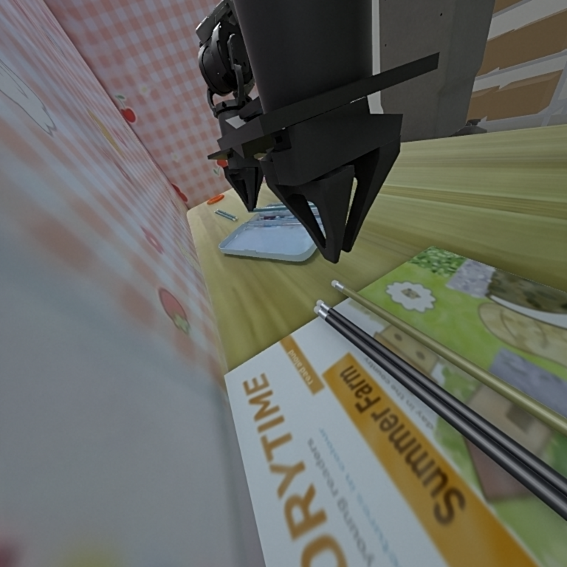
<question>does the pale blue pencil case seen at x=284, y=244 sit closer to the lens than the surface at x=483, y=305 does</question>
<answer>Nope.</answer>
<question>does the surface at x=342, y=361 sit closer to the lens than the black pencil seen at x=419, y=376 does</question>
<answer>Nope.</answer>
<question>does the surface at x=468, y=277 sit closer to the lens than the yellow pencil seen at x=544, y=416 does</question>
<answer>Nope.</answer>
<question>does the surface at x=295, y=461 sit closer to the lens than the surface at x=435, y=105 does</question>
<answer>Yep.</answer>
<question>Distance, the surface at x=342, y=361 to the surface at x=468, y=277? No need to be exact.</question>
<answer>Just about 0.13m.</answer>
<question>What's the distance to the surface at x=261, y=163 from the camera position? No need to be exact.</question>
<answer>0.13m, roughly.</answer>
